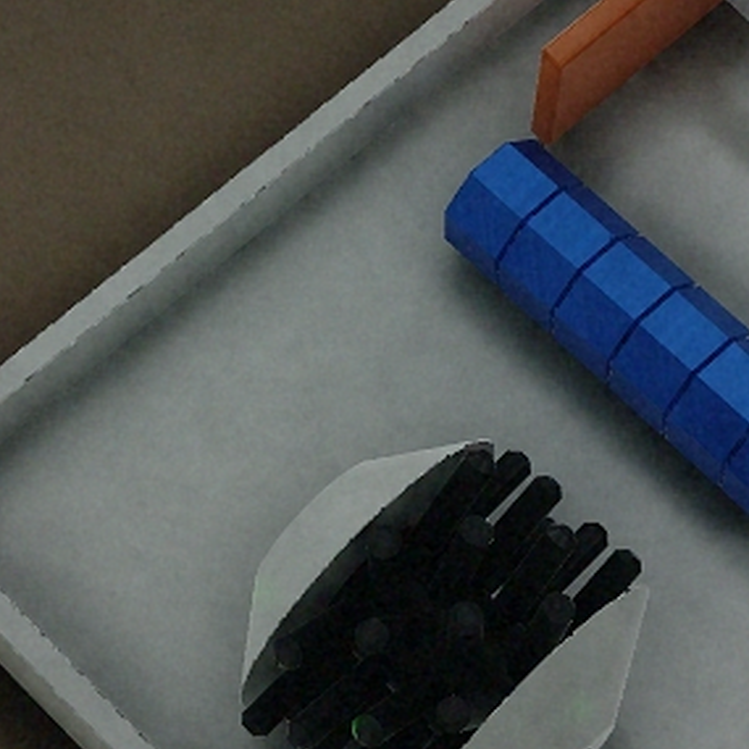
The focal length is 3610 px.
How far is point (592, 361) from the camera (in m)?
0.456
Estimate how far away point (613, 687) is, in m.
0.413
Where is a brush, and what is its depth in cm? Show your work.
Position in the image: (348, 590)
Endpoints: (249, 614), (643, 614)
Span in pixels = 643 - 249 = 394 px
Actual span ≈ 4.5 cm
Distance from the camera = focal length × actual span / span in pixels = 3610 × 4.5 / 394 = 41.2 cm
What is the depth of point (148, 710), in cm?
44.3
